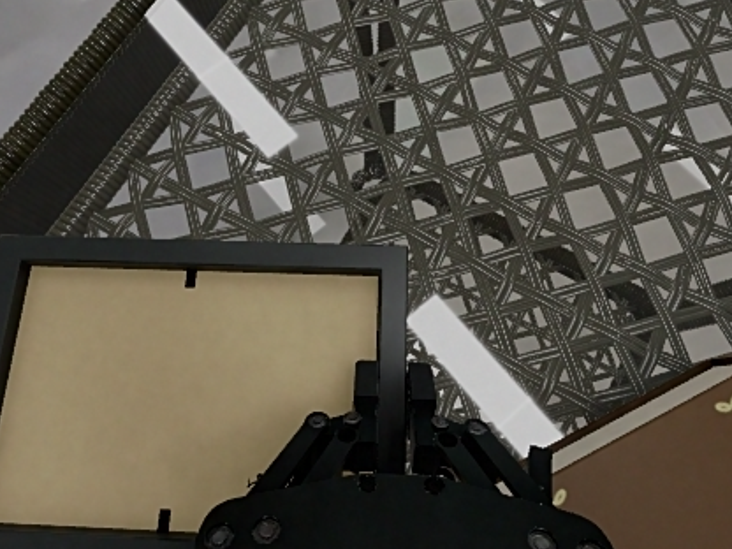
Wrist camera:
Find out if the point at column 55, row 102 is farther than 550 mm from the camera
(Y/N)
N
Depth reading at the point at column 152, row 282 in mm?
Estimated at 180 mm.
Could you estimate how far the point at column 479, row 424 is from the camera in mm?
Approximately 139 mm.
